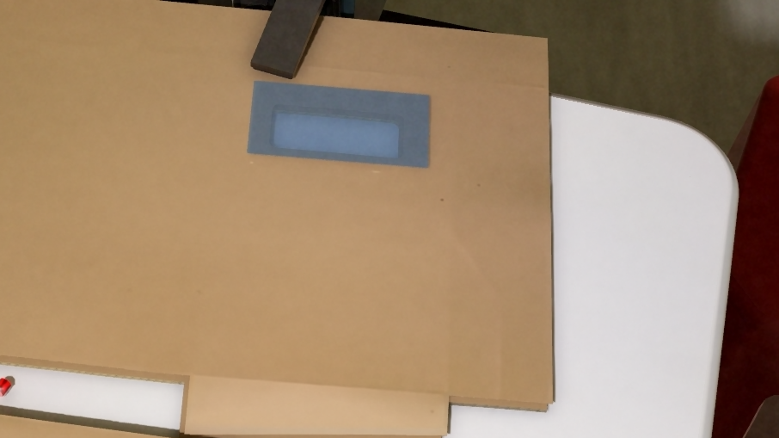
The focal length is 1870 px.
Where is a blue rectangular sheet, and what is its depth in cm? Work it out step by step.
Location: (293, 112)
Opposite edges: (250, 116), (428, 131)
Span in the image = sqrt((428 - 250)**2 + (131 - 116)**2) = 179 px
Real span ~ 9.5 cm
Distance from the camera = focal length * real span / span in the image = 1870 * 9.5 / 179 = 99.2 cm
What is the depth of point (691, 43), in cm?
214.7
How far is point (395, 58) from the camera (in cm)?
102.6
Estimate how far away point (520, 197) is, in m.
0.972
